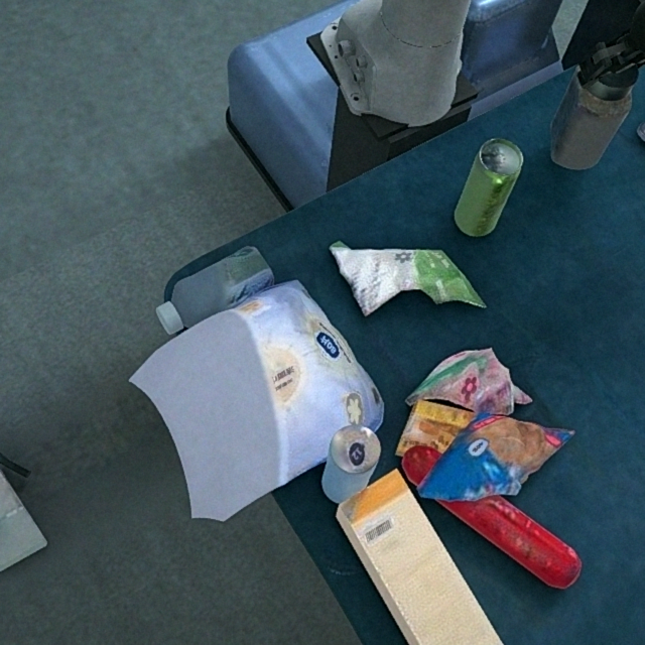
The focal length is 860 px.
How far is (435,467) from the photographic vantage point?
0.964m

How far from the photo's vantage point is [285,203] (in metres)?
1.810

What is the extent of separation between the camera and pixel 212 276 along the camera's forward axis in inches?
40.85

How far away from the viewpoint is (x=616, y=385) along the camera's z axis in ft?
3.529

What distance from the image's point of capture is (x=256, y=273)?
1.042 metres

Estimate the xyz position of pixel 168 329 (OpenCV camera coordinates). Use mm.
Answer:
(-184, 8, 1028)

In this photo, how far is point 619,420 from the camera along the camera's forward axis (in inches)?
41.58

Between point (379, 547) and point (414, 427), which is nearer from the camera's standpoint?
point (379, 547)

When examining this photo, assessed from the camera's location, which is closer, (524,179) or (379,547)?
(379,547)

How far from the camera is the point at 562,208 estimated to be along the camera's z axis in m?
1.182

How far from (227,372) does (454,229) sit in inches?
15.19

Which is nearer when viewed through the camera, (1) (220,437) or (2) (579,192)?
(1) (220,437)

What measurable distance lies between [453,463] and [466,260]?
0.299 metres

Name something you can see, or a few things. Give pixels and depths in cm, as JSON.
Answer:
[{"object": "white green snack bag", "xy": [374, 284], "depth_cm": 107.7}, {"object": "green can", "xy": [494, 175], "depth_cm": 102.5}, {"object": "long red package", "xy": [510, 521], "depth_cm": 94.7}, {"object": "tissue pack", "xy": [263, 357], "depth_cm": 97.4}]

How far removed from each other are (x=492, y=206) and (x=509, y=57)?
474 millimetres

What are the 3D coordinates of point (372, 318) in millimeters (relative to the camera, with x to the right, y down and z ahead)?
(63, -4, 1093)

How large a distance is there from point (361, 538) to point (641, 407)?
0.406 m

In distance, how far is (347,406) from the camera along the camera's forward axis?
965 millimetres
